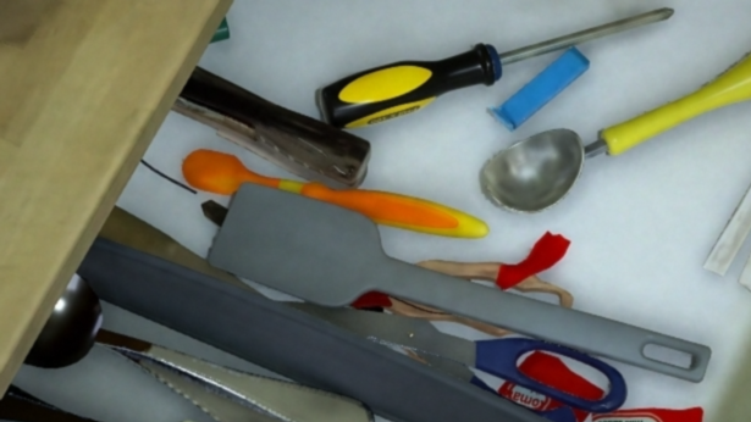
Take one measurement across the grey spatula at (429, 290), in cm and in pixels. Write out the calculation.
Actual size ≈ 24.2 cm
Edge pixels: (225, 218), (669, 376)
Apparent size = √((669 − 225)² + (376 − 218)²) = 471 px
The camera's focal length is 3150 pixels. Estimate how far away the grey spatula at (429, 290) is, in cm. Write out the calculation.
Distance from the camera = focal length × actual size / apparent size = 3150 × 24.2 / 471 = 161.8 cm
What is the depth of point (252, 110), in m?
1.63
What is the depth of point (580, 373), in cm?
160.3
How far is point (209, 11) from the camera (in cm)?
146.2
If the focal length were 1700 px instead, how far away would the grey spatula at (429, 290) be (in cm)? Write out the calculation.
Distance from the camera = focal length × actual size / apparent size = 1700 × 24.2 / 471 = 87.3 cm
